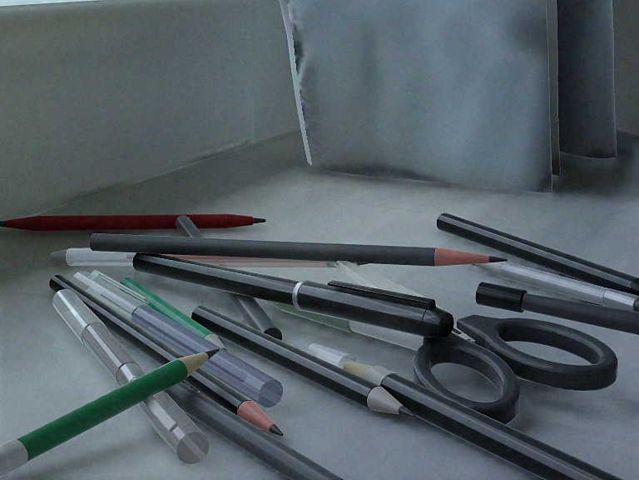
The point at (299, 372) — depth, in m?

0.419m

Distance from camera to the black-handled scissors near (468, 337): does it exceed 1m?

no

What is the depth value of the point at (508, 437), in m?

0.357m

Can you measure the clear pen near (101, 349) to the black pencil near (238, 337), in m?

0.051m

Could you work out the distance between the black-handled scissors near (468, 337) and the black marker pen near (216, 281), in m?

0.109m

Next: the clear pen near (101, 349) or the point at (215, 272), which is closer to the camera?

the clear pen near (101, 349)

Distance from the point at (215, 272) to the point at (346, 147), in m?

0.289m

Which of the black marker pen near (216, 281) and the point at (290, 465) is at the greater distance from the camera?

the black marker pen near (216, 281)

